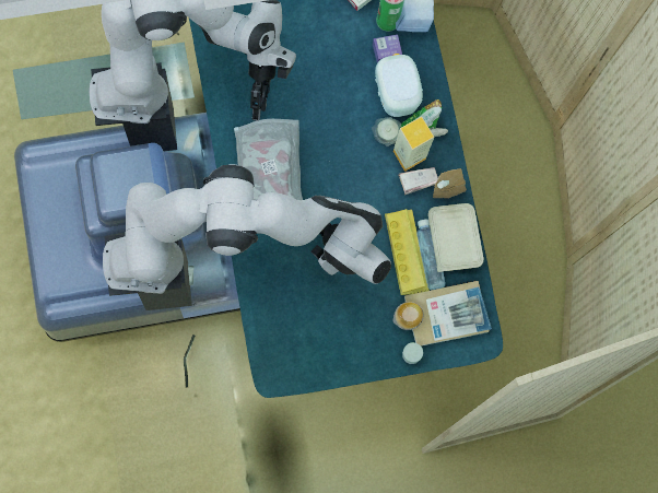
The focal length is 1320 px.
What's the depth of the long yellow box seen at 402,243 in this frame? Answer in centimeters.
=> The camera is 373 cm from the long yellow box seen at 402,243.
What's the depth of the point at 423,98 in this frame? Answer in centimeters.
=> The camera is 385 cm from the point at 423,98.
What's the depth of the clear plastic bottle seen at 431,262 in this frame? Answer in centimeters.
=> The camera is 369 cm from the clear plastic bottle seen at 431,262.
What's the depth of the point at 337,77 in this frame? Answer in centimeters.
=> The camera is 386 cm from the point at 337,77.
